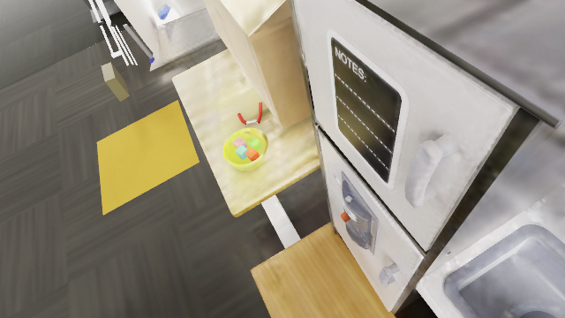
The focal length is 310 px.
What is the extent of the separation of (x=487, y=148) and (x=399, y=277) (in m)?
0.405

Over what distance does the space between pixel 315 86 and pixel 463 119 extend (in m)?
0.273

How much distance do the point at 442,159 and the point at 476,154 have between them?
0.041 m

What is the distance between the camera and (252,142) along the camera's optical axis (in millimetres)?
842

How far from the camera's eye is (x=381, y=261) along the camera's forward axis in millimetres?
605

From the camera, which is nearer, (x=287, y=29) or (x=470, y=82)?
(x=470, y=82)

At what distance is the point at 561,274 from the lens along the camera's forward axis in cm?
45.2

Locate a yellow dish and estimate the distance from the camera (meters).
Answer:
(248, 132), 0.873 meters

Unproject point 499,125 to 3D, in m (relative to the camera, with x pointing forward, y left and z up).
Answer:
(0.187, -0.133, 0.020)

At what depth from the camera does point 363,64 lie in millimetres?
298

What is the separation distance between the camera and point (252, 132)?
2.857 ft

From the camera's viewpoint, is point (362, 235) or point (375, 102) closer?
point (375, 102)

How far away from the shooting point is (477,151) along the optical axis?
216mm

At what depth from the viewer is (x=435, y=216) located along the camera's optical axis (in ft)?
1.057

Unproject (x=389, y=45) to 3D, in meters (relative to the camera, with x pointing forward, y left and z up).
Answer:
(0.246, -0.086, 0.091)

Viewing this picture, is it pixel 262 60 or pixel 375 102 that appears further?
pixel 262 60

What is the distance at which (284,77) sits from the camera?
2.444 feet

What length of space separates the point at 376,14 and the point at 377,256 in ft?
1.653
